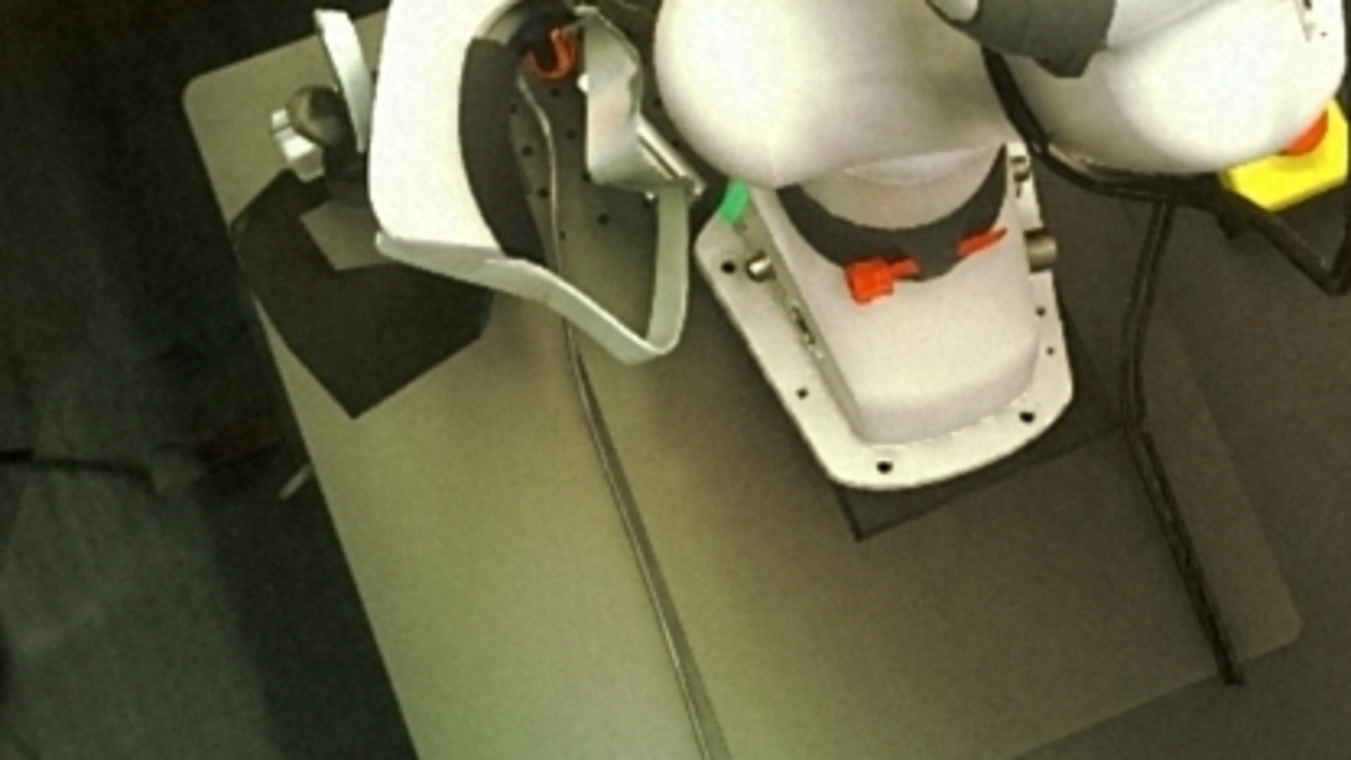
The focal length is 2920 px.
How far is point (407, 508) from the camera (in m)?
1.546
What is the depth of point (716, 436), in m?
1.554
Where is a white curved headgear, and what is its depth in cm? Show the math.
Position in the image: (427, 89)
Opposite edges: (481, 285), (603, 13)
Span in the image = sqrt((603 - 481)**2 + (285 - 13)**2) = 298 px
Real span ~ 15.4 cm
Depth = focal length * real span / span in the image = 2920 * 15.4 / 298 = 150.9 cm
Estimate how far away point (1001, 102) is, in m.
1.036
